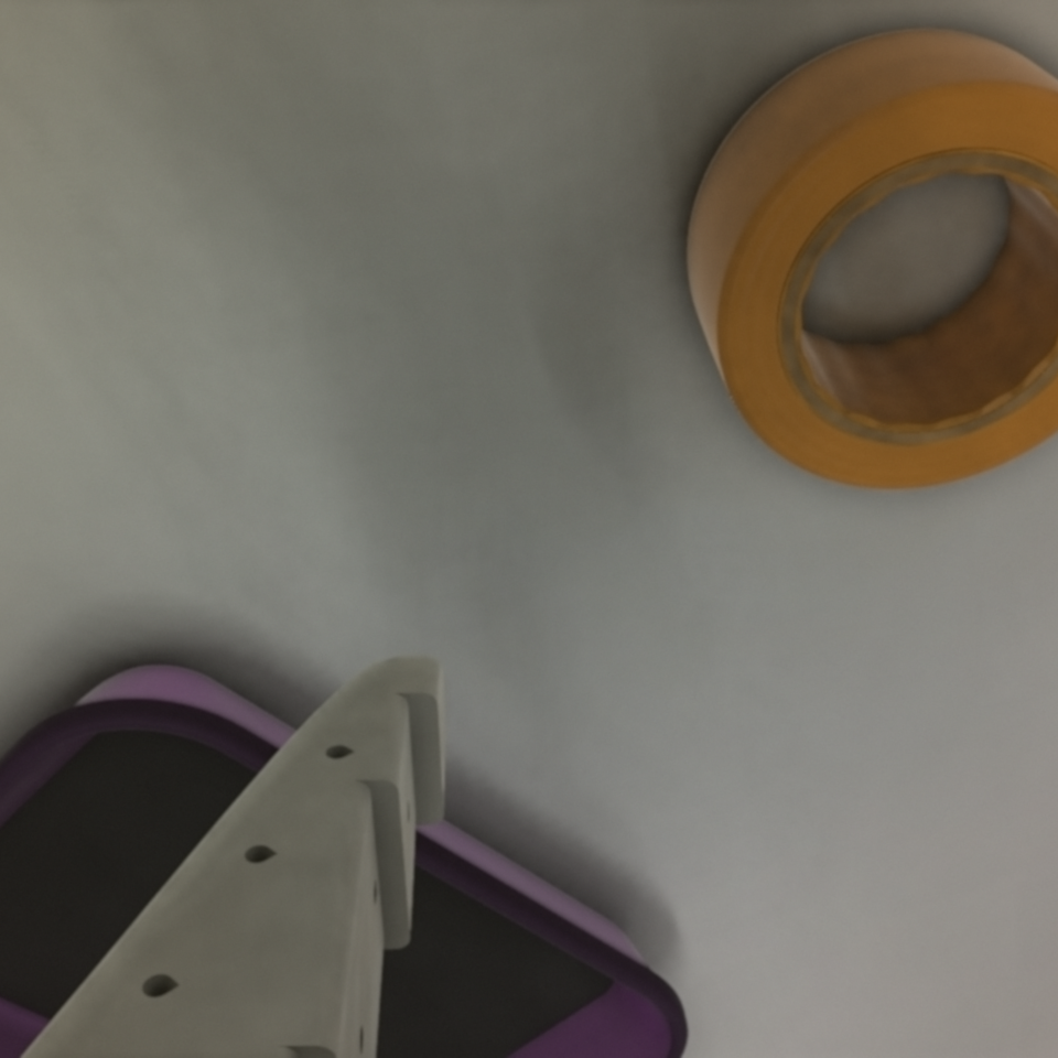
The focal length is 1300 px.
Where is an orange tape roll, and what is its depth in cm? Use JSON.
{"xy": [1014, 370], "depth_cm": 12.9}
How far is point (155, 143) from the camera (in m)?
0.128
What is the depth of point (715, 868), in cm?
19.4
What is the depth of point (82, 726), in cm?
14.8
